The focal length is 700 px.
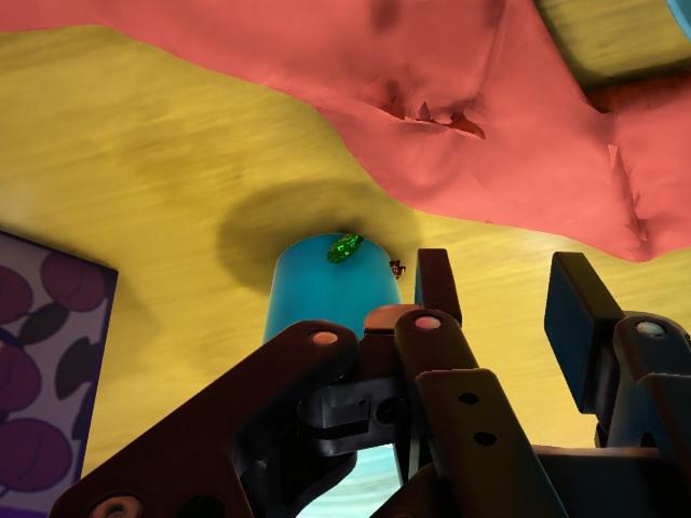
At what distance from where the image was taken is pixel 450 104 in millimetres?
228

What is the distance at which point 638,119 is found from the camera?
0.266 metres

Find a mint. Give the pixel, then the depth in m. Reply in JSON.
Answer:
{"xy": [342, 245], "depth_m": 0.319}

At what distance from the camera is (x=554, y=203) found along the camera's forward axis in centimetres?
29.3

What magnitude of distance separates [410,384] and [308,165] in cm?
20.8

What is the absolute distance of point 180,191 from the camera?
315mm

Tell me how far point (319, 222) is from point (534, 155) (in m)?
0.114

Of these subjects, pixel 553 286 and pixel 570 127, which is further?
pixel 570 127

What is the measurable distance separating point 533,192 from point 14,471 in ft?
0.775

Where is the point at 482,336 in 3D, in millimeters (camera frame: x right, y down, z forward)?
(85, 48, 431)

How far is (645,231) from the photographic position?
33.6 cm

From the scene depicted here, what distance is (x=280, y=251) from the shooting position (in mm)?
354

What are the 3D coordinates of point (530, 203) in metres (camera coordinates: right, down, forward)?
(0.079, -0.024, 0.293)

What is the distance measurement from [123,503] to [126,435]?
1.549 feet

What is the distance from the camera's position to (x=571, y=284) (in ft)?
0.485

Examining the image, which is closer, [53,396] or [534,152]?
[534,152]

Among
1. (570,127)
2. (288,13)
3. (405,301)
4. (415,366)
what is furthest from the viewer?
(405,301)

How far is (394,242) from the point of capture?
35.1 centimetres
